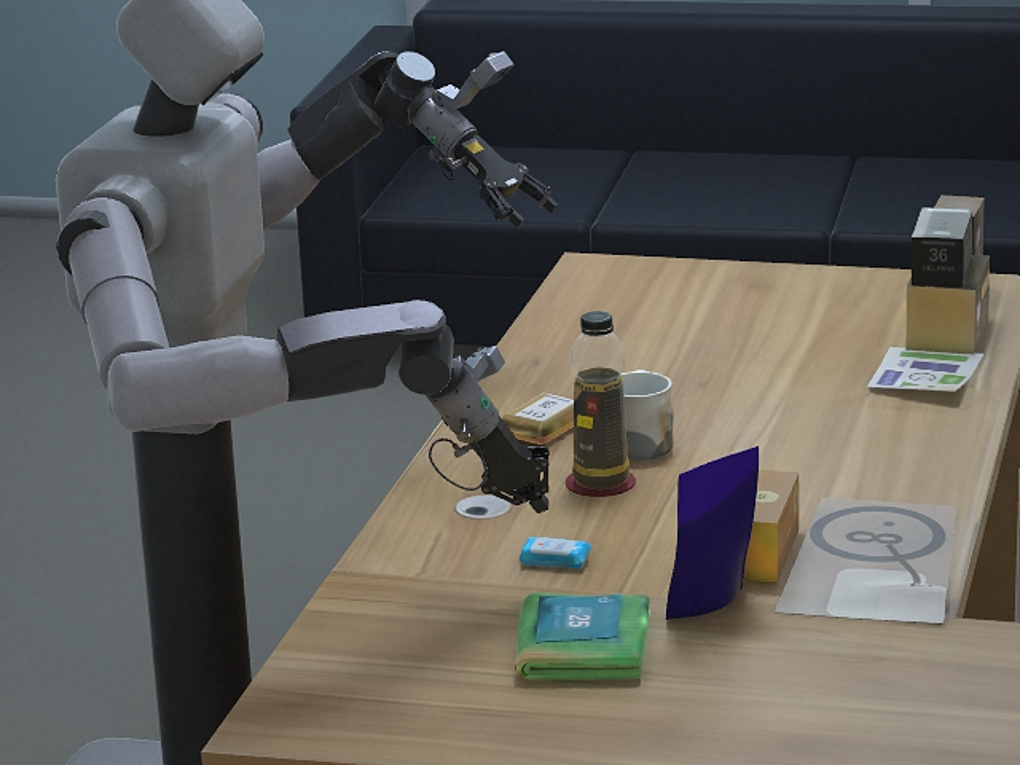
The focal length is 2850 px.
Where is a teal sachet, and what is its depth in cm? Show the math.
Position in the image: (584, 611)
Opposite edges: (537, 620), (619, 618)
Span in pixels = sqrt((619 - 537)^2 + (620 - 618)^2) = 82 px
Real span ≈ 9.6 cm
Depth = focal length * real span / span in pixels = 2850 * 9.6 / 82 = 333.7 cm
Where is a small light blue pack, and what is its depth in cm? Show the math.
Position in the image: (572, 553)
Opposite edges: (521, 550), (587, 555)
Span in pixels = sqrt((587 - 521)^2 + (555 - 550)^2) = 66 px
Real span ≈ 8.1 cm
Depth = focal length * real span / span in pixels = 2850 * 8.1 / 66 = 349.8 cm
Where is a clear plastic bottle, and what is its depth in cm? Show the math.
Position in the image: (590, 450)
Opposite edges: (596, 331), (601, 489)
Span in pixels = sqrt((601 - 596)^2 + (489 - 331)^2) = 158 px
Real span ≈ 21.2 cm
Depth = focal length * real span / span in pixels = 2850 * 21.2 / 158 = 382.4 cm
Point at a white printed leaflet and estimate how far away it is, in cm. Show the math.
Position in the image: (896, 359)
Opposite edges: (878, 367), (973, 371)
Span in pixels = sqrt((973 - 878)^2 + (371 - 367)^2) = 95 px
Real span ≈ 13.4 cm
Depth = focal length * real span / span in pixels = 2850 * 13.4 / 95 = 402.0 cm
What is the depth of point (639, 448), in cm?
377.2
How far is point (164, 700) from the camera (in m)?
3.83
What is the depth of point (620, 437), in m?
3.67
